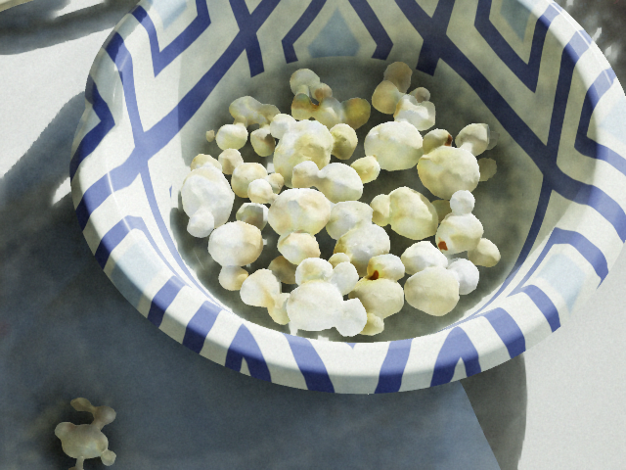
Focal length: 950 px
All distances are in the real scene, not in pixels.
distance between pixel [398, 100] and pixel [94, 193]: 99 millimeters.
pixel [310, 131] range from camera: 271 millimeters.
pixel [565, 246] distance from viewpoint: 230 millimeters.
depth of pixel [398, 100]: 285 millimeters.
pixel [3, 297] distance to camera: 260 millimeters.
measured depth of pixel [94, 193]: 234 millimeters.
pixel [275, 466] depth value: 238 millimeters.
